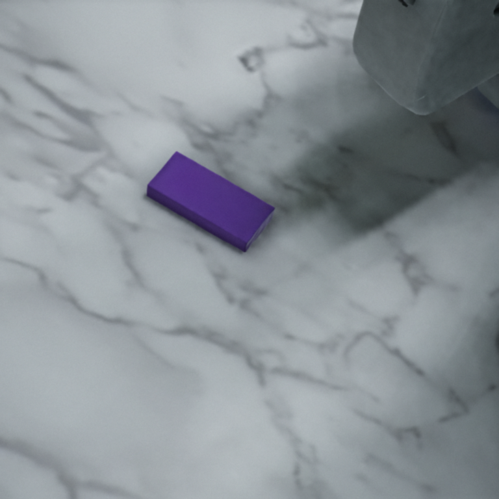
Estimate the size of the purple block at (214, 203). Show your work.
Actual span ≈ 4.4 cm
Opposite edges: (158, 171), (262, 231)
Span in the image = sqrt((262 - 158)^2 + (231 - 171)^2) = 120 px
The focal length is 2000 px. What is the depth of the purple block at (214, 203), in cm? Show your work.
Distance from the camera = focal length * actual span / span in the image = 2000 * 4.4 / 120 = 73.3 cm
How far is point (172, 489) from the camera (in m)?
0.66
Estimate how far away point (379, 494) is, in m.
0.67
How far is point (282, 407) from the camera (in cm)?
68.3
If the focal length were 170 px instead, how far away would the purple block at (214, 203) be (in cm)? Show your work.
Distance from the camera = focal length * actual span / span in the image = 170 * 4.4 / 120 = 6.2 cm
